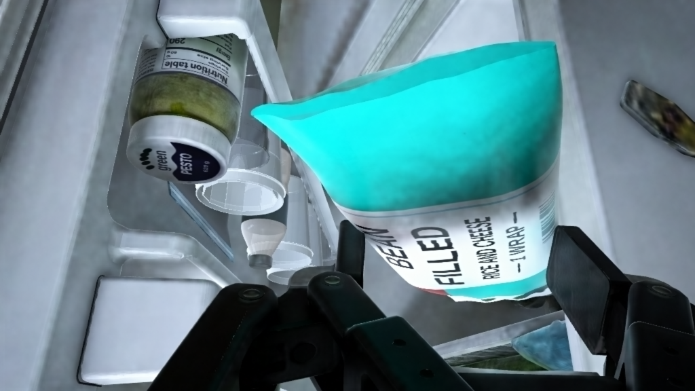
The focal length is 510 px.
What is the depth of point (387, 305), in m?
0.988
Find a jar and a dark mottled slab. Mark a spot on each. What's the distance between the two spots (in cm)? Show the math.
Jar: at (184, 89), depth ≈ 36.5 cm
Dark mottled slab: at (659, 117), depth ≈ 33.7 cm
Gap across the image ≈ 32.3 cm
Depth gap = 36.5 − 33.7 = 2.8 cm
Total distance = √(gap across the image² + depth gap²) = √(32.3² + 2.8²) = 32.4 cm
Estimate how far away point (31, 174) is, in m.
0.280
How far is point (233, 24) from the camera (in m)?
0.372
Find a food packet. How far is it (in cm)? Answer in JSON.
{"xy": [422, 180], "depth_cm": 10.2}
